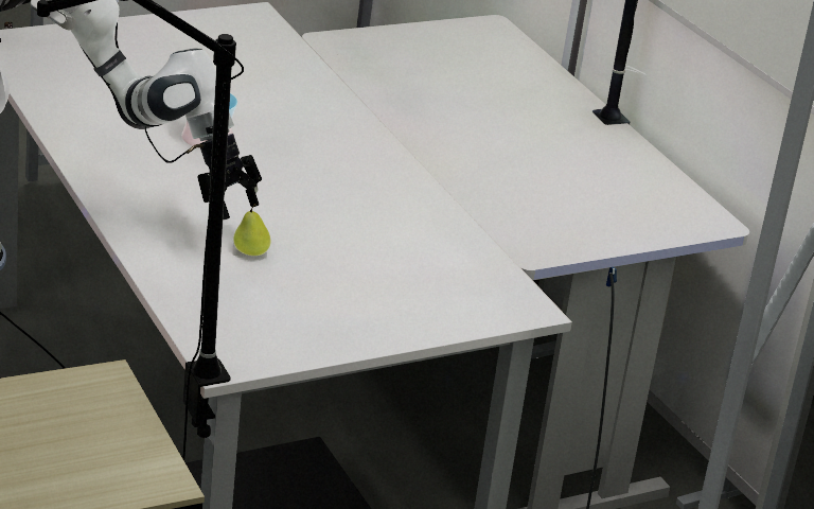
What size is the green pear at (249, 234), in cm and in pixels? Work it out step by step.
Physical size ~ 8.3 cm
Opposite edges: (242, 219), (260, 255)
Size in pixels = sqrt((260 - 242)**2 + (255 - 219)**2) = 40 px
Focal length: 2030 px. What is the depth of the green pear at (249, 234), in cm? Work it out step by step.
Depth = focal length * physical size / size in pixels = 2030 * 8.3 / 40 = 421.2 cm
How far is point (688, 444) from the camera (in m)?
5.130
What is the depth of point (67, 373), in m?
3.887
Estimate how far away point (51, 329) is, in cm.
526.7
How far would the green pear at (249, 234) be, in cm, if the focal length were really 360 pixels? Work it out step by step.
Depth = focal length * physical size / size in pixels = 360 * 8.3 / 40 = 74.7 cm
